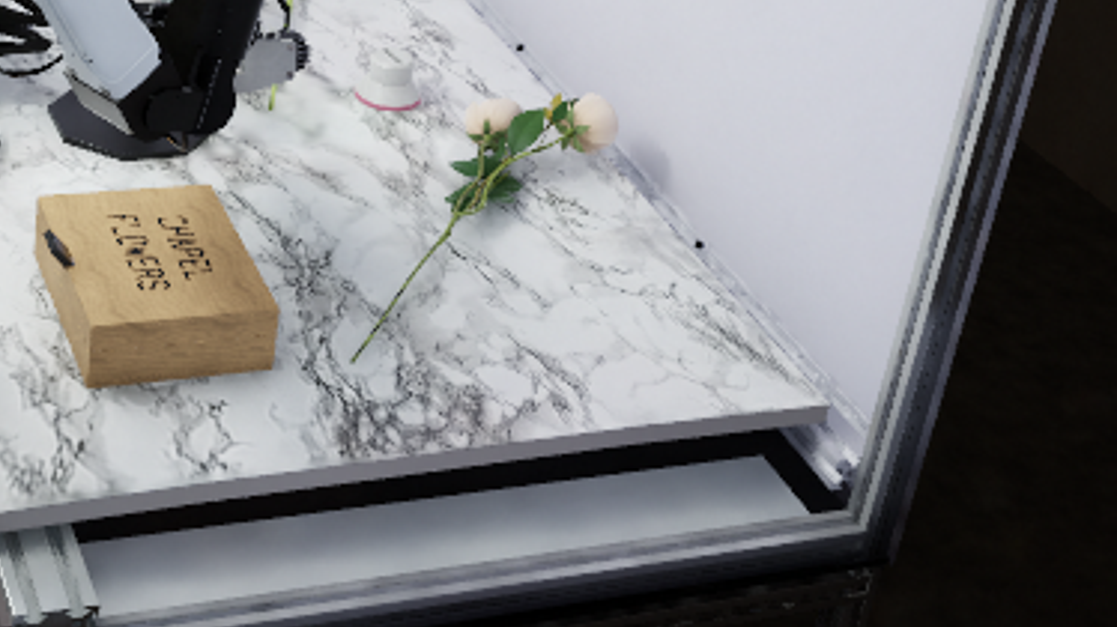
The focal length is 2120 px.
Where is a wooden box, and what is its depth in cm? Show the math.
Pixel: (109, 291)
Endpoints: (51, 293), (259, 271)
Span in pixels = sqrt((259 - 51)^2 + (293 - 271)^2) = 209 px
True span ≈ 16.9 cm
Distance = focal length * true span / span in pixels = 2120 * 16.9 / 209 = 171.4 cm
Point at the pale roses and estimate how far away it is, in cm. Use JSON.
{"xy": [592, 126], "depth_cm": 203.4}
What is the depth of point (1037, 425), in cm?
317.1
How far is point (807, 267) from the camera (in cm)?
185.2
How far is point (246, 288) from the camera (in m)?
1.684
